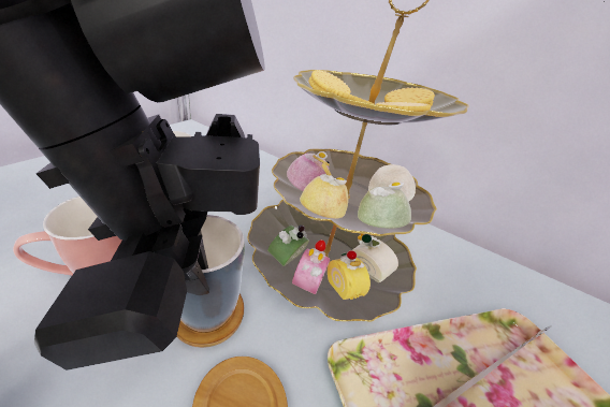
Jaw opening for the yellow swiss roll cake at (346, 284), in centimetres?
5.3 centimeters.
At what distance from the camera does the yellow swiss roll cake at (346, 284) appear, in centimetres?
34.0 centimeters.
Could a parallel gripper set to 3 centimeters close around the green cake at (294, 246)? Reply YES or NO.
NO.
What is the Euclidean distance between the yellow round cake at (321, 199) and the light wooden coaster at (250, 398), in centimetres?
21.3 centimeters.
